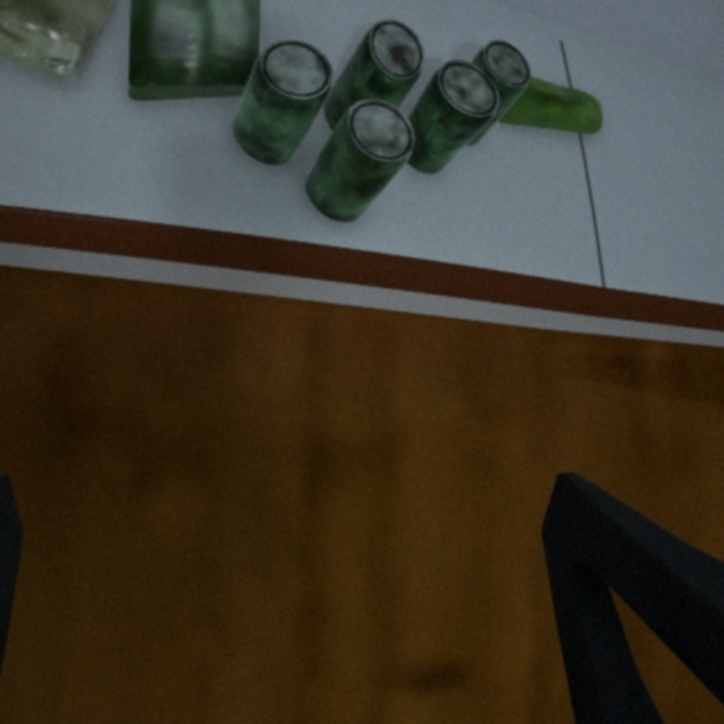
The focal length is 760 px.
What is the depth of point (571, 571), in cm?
10.8
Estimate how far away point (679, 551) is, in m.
0.08
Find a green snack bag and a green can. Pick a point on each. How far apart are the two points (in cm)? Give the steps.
Green snack bag: pixel (210, 31), depth ≈ 65.5 cm
Green can: pixel (450, 99), depth ≈ 61.1 cm
Offset across the image ≈ 22.1 cm
Depth offset = 65.5 − 61.1 = 4.4 cm
Straight-line distance = √(offset across the image² + depth offset²) = √(22.1² + 4.4²) = 22.5 cm
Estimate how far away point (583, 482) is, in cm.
11.0
